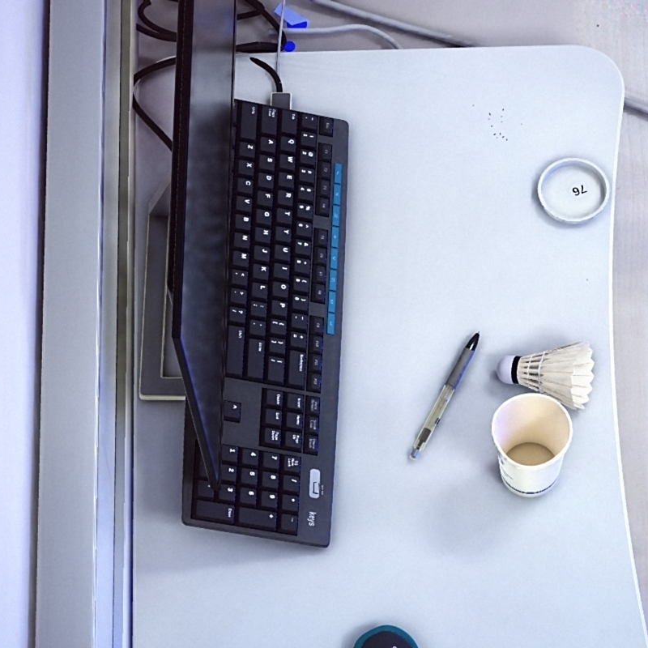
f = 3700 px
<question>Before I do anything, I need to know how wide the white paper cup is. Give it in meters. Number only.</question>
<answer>0.07</answer>
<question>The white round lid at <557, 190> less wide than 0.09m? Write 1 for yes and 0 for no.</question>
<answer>1</answer>
